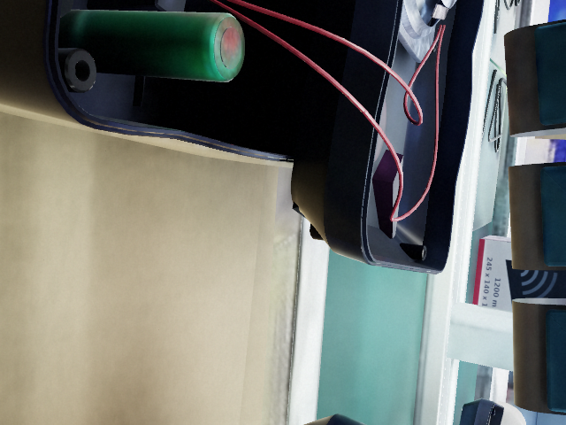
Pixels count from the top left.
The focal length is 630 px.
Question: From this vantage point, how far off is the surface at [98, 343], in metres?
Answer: 0.276

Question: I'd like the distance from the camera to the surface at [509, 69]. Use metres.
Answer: 0.150

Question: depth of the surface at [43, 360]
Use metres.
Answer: 0.249

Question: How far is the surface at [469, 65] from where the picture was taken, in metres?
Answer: 0.345

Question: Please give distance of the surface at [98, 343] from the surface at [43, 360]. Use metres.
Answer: 0.030

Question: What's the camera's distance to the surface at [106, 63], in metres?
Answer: 0.198

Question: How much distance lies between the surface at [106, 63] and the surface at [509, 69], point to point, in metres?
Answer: 0.120

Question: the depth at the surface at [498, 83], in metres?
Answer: 1.171

